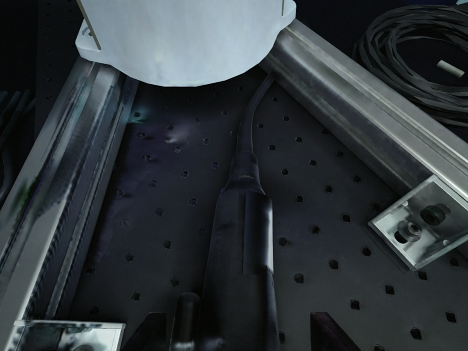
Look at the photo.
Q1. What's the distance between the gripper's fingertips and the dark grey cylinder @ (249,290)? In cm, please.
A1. 2.1

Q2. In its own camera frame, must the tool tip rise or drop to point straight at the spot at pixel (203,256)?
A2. up

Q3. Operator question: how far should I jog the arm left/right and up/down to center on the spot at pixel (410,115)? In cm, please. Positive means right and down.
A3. (12.4, -11.8)

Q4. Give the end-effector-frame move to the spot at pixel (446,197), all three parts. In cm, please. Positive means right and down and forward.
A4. (12.7, -5.9, 3.8)

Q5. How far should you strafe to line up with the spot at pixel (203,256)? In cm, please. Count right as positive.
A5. -2.3

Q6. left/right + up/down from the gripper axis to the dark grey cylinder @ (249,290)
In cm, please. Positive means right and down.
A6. (0.6, -1.2)

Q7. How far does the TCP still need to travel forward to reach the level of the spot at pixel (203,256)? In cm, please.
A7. 6.0

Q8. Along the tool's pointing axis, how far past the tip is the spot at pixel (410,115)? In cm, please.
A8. 5.9

